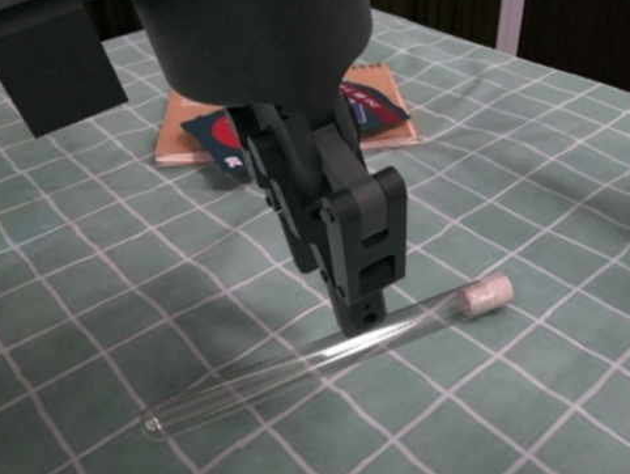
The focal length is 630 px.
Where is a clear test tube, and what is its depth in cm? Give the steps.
Pixel: (425, 318)
Endpoints: (141, 428), (488, 289)
Span in the image = √((488 - 141)² + (428 - 289)²) = 374 px
Actual span ≈ 19.5 cm
Depth = focal length × actual span / span in the image = 630 × 19.5 / 374 = 32.8 cm
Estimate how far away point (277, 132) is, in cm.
21.9
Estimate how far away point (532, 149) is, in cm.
51.0
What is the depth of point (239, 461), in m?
0.295
